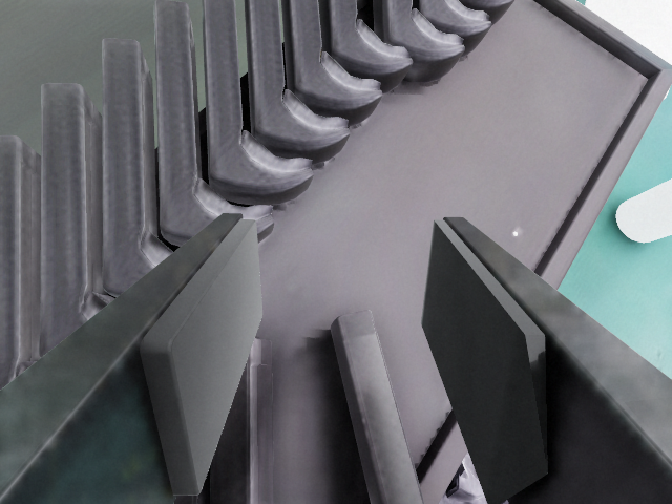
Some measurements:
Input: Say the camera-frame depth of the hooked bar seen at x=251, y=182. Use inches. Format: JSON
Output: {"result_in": 5.2}
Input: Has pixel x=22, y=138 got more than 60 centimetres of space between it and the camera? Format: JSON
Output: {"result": false}
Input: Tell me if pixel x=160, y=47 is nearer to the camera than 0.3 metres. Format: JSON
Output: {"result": true}
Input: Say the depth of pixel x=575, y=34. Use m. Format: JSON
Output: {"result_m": 0.213}
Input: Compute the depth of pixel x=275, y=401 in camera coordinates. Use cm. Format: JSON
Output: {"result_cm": 13.3}
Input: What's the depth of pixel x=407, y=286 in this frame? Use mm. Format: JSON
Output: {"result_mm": 153}
